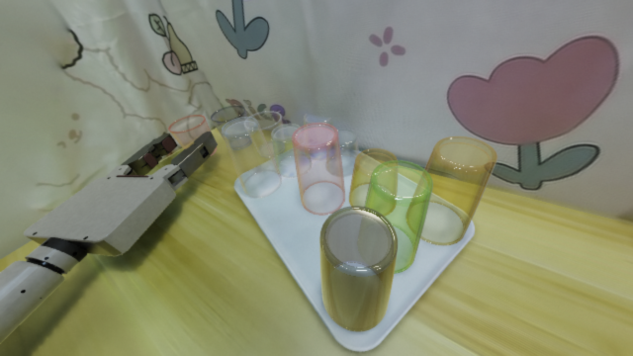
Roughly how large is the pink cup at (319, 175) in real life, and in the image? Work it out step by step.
Actual size ≈ 15.2 cm
Opposite edges: (313, 122), (325, 214)
Size in the image = √((325 − 313)² + (214 − 122)²) = 93 px
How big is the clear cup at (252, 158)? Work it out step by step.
Actual size ≈ 14.9 cm
Opposite edges: (236, 118), (267, 195)
Size in the image = √((267 − 236)² + (195 − 118)²) = 83 px
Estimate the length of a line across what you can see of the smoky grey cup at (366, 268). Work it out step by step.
Actual size ≈ 6.4 cm
Opposite edges: (320, 268), (394, 268)
Size in the image = 394 − 320 = 74 px
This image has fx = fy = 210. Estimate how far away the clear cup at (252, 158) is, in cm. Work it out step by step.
Distance = focal length × actual size / size in the image = 210 × 14.9 / 83 = 37.7 cm
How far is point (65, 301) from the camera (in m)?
0.307
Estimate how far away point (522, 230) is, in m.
0.309
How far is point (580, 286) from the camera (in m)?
0.252
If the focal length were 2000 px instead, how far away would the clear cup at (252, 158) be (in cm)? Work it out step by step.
Distance = focal length × actual size / size in the image = 2000 × 14.9 / 83 = 359.0 cm
